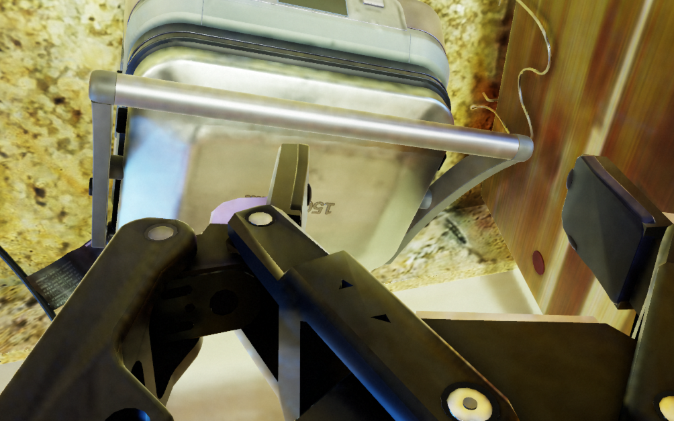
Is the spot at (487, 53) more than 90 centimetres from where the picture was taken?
No.
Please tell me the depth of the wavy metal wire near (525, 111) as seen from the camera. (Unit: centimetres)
It's 60.8 centimetres away.
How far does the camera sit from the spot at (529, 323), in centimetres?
It's roughly 9.9 centimetres from the lens.
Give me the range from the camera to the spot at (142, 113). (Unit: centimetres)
47.9 centimetres from the camera.
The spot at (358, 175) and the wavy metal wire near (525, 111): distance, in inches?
Looks like 7.4 inches.
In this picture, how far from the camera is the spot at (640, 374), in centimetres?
Close to 8.0 centimetres.
